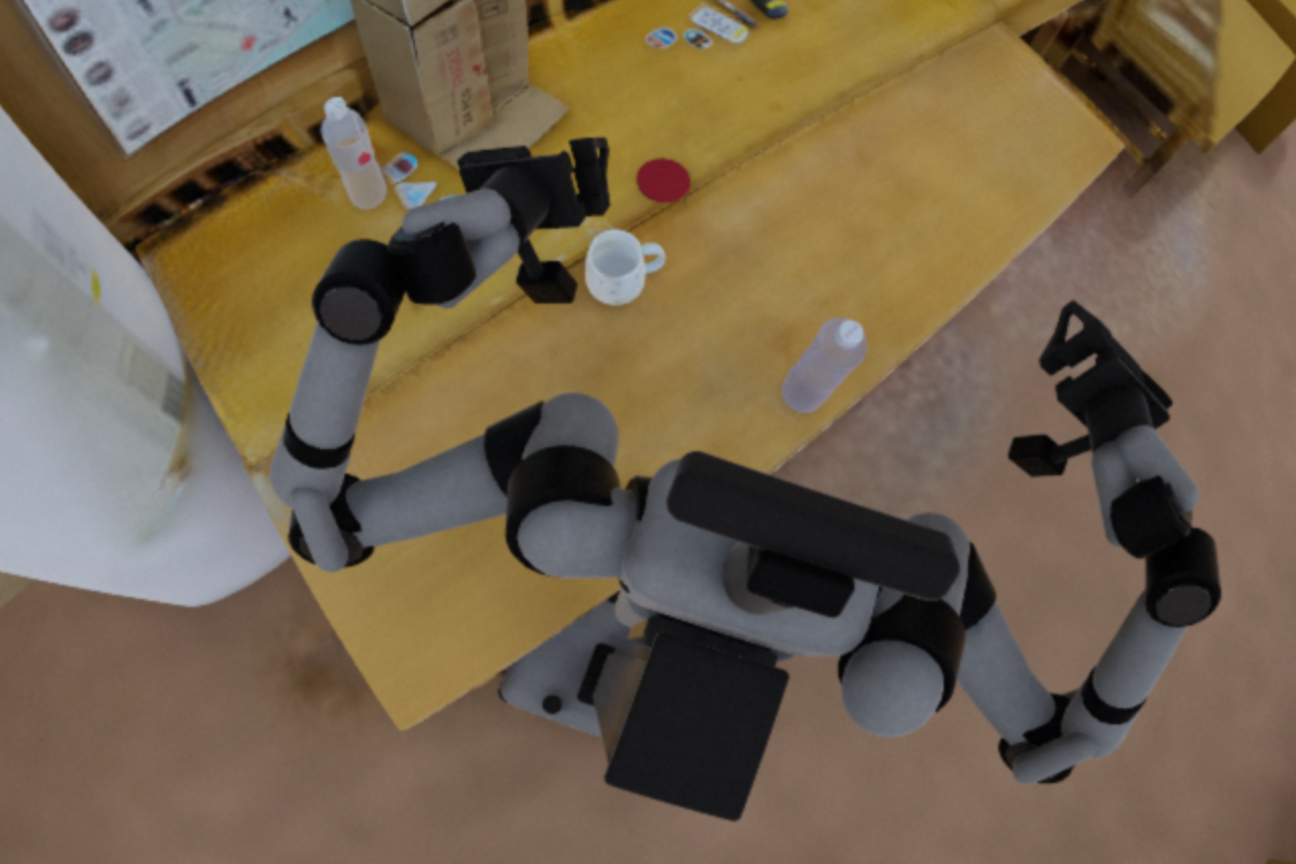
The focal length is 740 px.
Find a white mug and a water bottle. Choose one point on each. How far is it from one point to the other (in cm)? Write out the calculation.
White mug: at (622, 268), depth ≈ 118.6 cm
Water bottle: at (353, 152), depth ≈ 101.5 cm
Gap in the image plane ≈ 42.5 cm
Depth gap = 118.6 - 101.5 = 17.1 cm
Distance = sqrt(gap in the image plane^2 + depth gap^2) = sqrt(42.5^2 + 17.1^2) = 45.8 cm
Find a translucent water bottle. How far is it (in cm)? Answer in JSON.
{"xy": [802, 397], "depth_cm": 106.1}
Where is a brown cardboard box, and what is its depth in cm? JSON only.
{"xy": [422, 15], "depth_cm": 93.1}
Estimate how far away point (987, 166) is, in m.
1.360
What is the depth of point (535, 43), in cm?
132.9
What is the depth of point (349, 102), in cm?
119.9
